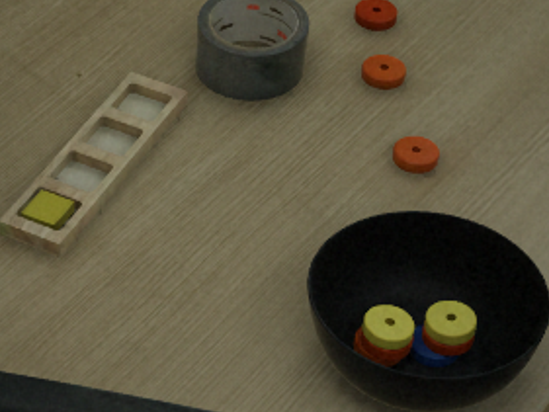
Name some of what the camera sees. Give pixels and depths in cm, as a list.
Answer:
- grey tape roll [284,67]: 167.3 cm

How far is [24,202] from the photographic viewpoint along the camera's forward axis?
60.98 inches

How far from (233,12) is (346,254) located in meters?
0.324

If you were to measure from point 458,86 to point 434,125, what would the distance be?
0.059m

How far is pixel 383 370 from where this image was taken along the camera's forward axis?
137.1cm

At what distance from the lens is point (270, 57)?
165.8cm

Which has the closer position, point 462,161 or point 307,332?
point 307,332

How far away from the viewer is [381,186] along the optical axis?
161.5cm

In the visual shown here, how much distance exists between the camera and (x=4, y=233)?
1.536 meters

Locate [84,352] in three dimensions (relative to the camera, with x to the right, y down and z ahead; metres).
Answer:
(-0.136, 0.105, 1.453)

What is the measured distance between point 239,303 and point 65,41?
1.141ft

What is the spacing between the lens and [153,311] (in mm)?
1490

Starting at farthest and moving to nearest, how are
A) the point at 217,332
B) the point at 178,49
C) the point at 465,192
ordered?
the point at 178,49 > the point at 465,192 > the point at 217,332

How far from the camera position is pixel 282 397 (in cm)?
143.4

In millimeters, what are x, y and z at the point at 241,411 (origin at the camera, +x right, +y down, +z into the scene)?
(-23, 144, 1421)

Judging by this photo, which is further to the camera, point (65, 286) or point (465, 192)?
point (465, 192)

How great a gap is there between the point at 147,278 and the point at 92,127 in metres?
0.169

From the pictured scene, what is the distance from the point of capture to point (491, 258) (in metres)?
1.490
